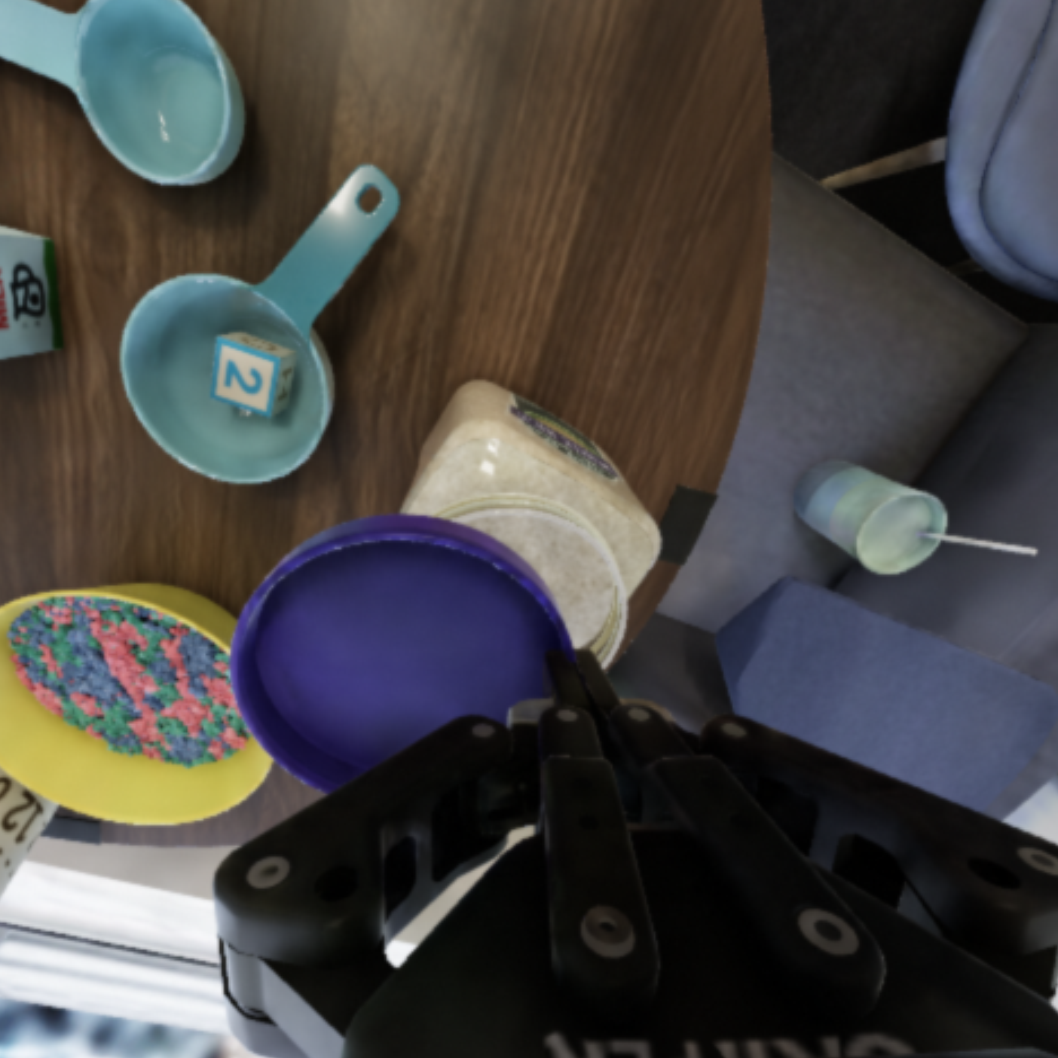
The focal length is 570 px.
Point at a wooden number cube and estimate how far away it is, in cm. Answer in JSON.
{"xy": [252, 367], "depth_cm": 28.0}
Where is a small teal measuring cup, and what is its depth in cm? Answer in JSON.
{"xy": [177, 82], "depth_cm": 25.2}
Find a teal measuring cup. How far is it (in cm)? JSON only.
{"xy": [308, 274], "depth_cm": 24.4}
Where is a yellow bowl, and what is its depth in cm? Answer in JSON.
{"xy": [170, 796], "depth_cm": 38.9}
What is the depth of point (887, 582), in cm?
110.0
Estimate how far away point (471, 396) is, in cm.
26.8
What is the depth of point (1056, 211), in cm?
86.4
